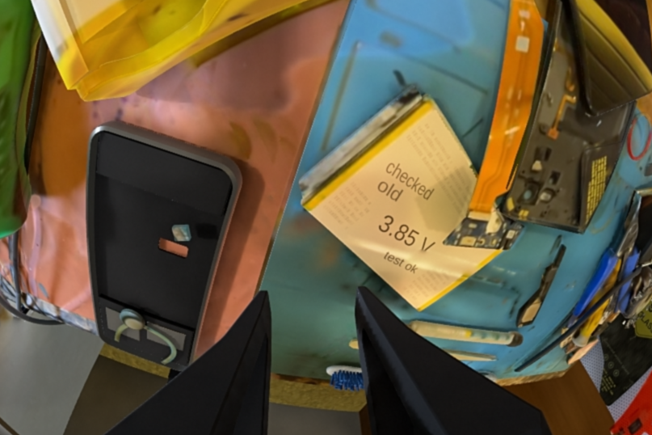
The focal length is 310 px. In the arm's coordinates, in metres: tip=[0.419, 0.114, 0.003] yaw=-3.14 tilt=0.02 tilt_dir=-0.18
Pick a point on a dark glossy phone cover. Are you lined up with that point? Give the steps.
Dark glossy phone cover: at (603, 47)
Going straight down, the gripper lands at: (310, 246)
Offset right in the image ≈ 0.134 m
Offset up in the image ≈ 0.104 m
Image right, in the arm's axes = (cos(yaw), sin(yaw)) = (cos(-3.14), sin(-3.14)) = (-1.000, -0.002)
Image up, in the arm's axes = (-sin(yaw), cos(yaw)) = (0.002, -1.000)
Move = offset right × image right + offset up × image up = 0.134 × (-1.000, -0.002) + 0.104 × (0.002, -1.000) = (-0.134, -0.104) m
Goal = tip + move = (0.419, 0.114) + (-0.134, -0.104) = (0.285, 0.010) m
Distance to move = √((-0.134)² + (-0.104)²) = 0.170 m
Lined up (within 0.02 m)? 0.170 ≥ 0.02, so no
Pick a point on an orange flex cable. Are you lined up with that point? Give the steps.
Orange flex cable: at (510, 103)
Going straight down, the gripper lands at: (310, 246)
Offset right in the image ≈ 0.082 m
Offset up in the image ≈ 0.068 m
Image right, in the arm's axes = (cos(yaw), sin(yaw)) = (cos(-3.14), sin(-3.14)) = (-1.000, -0.002)
Image up, in the arm's axes = (-sin(yaw), cos(yaw)) = (0.002, -1.000)
Move = offset right × image right + offset up × image up = 0.082 × (-1.000, -0.002) + 0.068 × (0.002, -1.000) = (-0.082, -0.068) m
Goal = tip + move = (0.419, 0.114) + (-0.082, -0.068) = (0.337, 0.046) m
Distance to move = √((-0.082)² + (-0.068)²) = 0.107 m
Lined up (within 0.02 m)? 0.107 ≥ 0.02, so no
